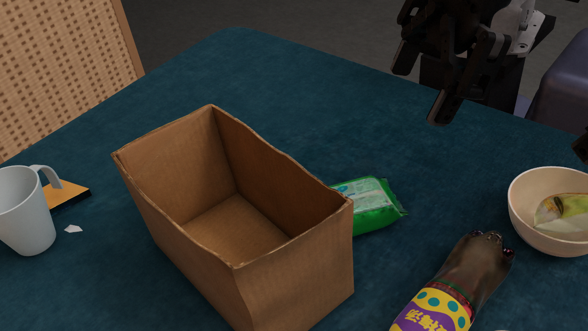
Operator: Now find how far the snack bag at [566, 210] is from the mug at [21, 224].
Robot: Around 63.4 centimetres
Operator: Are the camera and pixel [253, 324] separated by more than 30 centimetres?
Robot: Yes
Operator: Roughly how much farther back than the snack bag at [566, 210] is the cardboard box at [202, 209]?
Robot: Around 15.6 centimetres
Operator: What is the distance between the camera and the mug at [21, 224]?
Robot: Around 66.2 centimetres
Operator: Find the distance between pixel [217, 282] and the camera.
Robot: Around 53.1 centimetres
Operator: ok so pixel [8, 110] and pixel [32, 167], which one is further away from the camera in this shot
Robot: Pixel [8, 110]
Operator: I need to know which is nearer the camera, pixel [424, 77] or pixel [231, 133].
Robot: Pixel [231, 133]
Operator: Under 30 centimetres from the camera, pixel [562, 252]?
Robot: No
